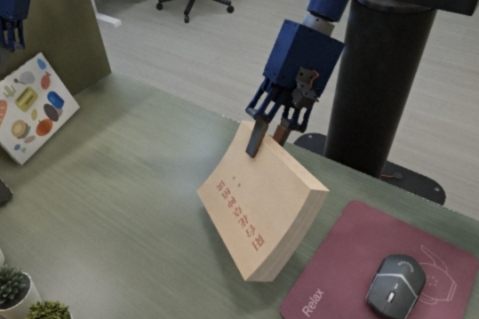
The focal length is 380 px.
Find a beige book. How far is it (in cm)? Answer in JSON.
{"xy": [254, 201], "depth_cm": 53.3}
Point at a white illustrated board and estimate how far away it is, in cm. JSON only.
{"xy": [32, 107], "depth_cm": 82.3}
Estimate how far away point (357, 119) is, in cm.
85.4
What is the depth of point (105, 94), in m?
0.975
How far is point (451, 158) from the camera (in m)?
1.759
